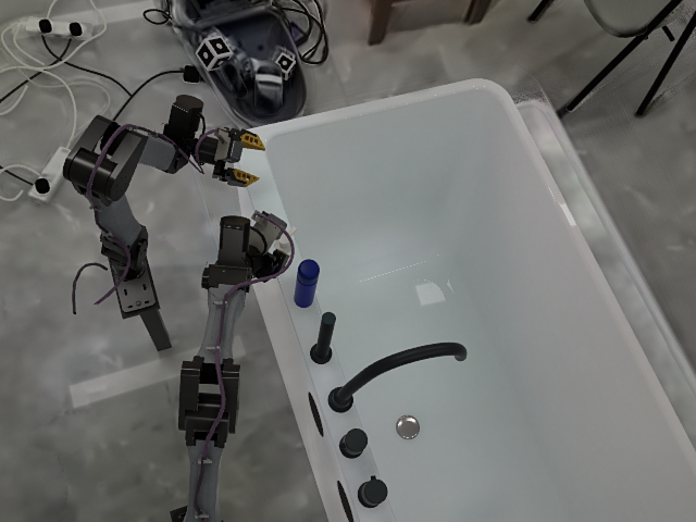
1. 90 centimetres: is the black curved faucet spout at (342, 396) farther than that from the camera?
Yes
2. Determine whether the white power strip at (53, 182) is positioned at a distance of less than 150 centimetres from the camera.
No
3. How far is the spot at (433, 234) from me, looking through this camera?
206 centimetres, roughly.
